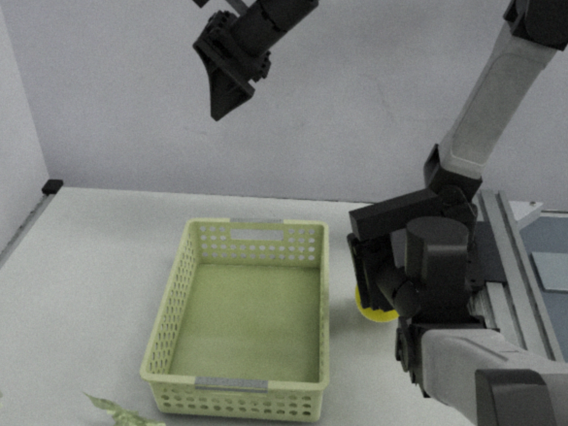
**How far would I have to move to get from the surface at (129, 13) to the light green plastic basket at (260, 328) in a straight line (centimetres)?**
It's about 53.8 centimeters.

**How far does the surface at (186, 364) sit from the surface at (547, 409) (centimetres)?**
Looks like 53.0 centimeters.

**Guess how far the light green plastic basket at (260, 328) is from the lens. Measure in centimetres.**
I'd estimate 81.2 centimeters.

